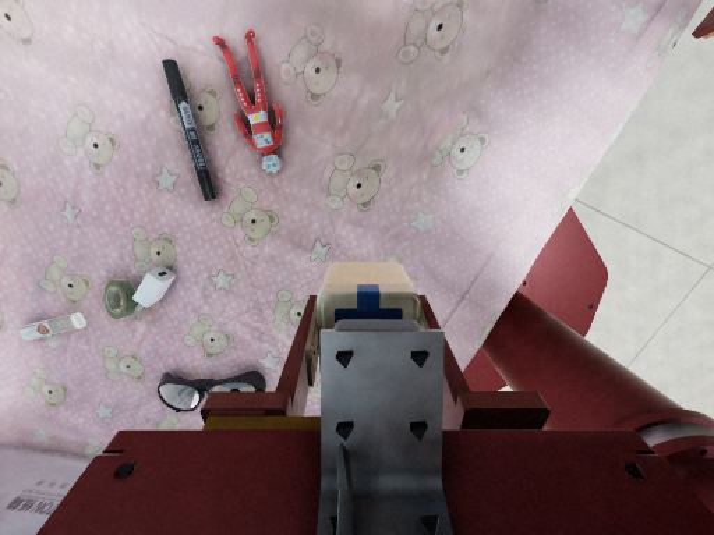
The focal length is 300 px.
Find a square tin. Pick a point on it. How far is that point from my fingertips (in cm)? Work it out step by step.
Where the fingertips would meet: at (367, 314), depth ~ 16.0 cm
Square tin: at (343, 270), depth ~ 16.4 cm
Ahead = object depth - fingertip depth = 16.4 - 16.0 = 0.4 cm
Right of the fingertips ~ -1.3 cm
Down from the fingertips ~ -2.3 cm
Distance = sqrt(ahead**2 + right**2 + down**2) = sqrt(0.4**2 + (-1.3)**2 + (-2.3)**2) = 2.7 cm
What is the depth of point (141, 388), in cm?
42.2
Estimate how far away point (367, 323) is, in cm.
7.7
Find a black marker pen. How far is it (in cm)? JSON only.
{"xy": [200, 162], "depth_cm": 32.1}
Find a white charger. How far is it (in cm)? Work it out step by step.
Location: (151, 286)
Edge pixels: (138, 309), (165, 268)
Span in the image = sqrt((165 - 138)**2 + (309 - 268)**2) = 49 px
Physical span ~ 6.2 cm
Depth = focal length * physical span / span in the image = 300 * 6.2 / 49 = 38.0 cm
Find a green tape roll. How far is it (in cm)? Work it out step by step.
Location: (115, 309)
Edge pixels: (117, 280), (122, 318)
Span in the image = sqrt((122 - 117)**2 + (318 - 280)**2) = 38 px
Physical span ~ 4.7 cm
Depth = focal length * physical span / span in the image = 300 * 4.7 / 38 = 37.1 cm
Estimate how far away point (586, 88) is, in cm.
31.3
